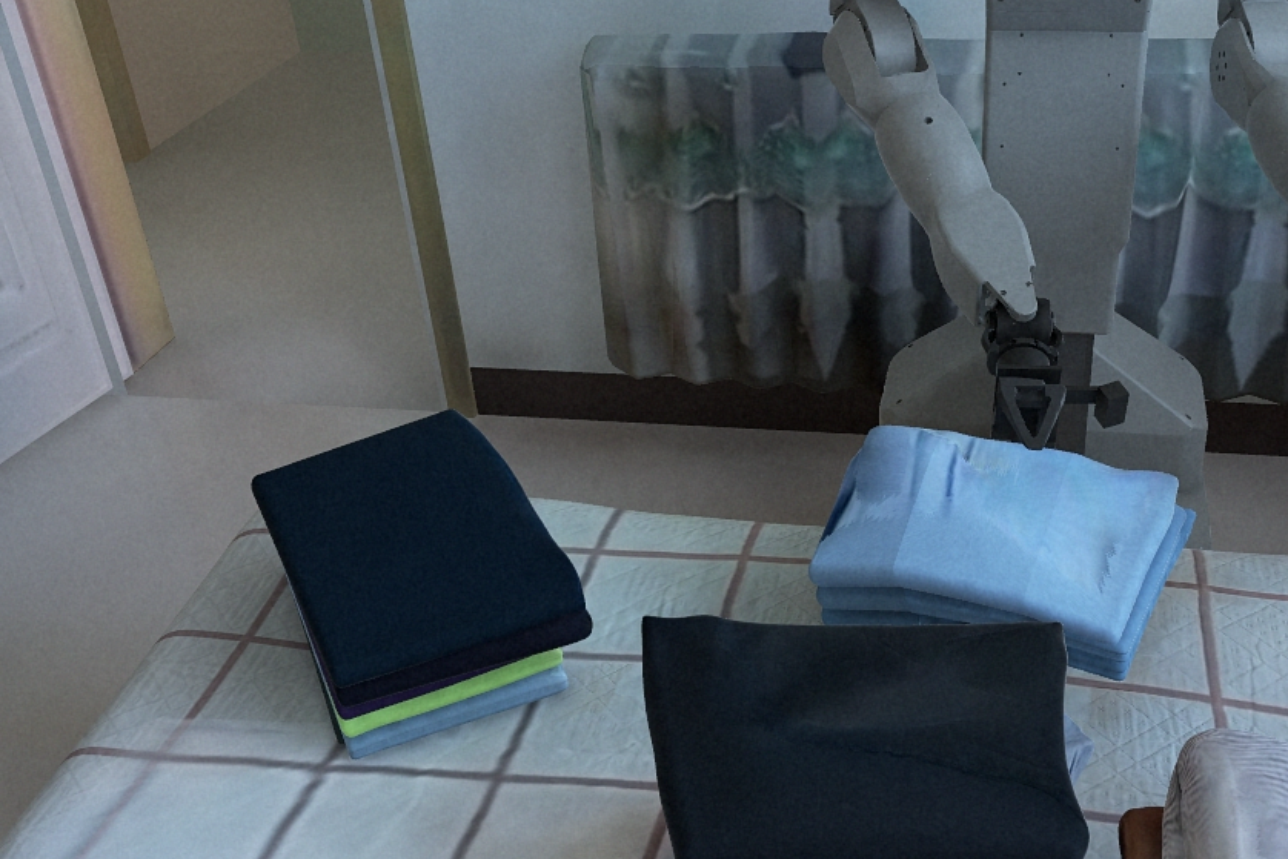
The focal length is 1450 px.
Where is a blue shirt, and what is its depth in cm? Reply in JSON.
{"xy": [468, 710], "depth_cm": 138.8}
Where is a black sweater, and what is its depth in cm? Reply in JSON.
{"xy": [975, 710], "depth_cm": 106.7}
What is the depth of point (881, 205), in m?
2.398
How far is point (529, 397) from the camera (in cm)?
289.5
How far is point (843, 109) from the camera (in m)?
2.342
